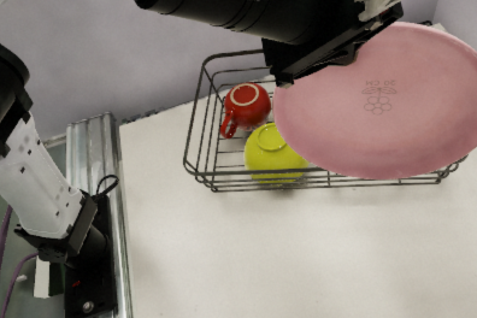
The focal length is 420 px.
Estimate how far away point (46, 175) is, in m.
0.451
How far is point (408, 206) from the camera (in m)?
0.648
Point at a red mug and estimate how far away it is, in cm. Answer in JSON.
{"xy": [246, 98], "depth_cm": 71.8}
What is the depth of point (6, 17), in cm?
65.5
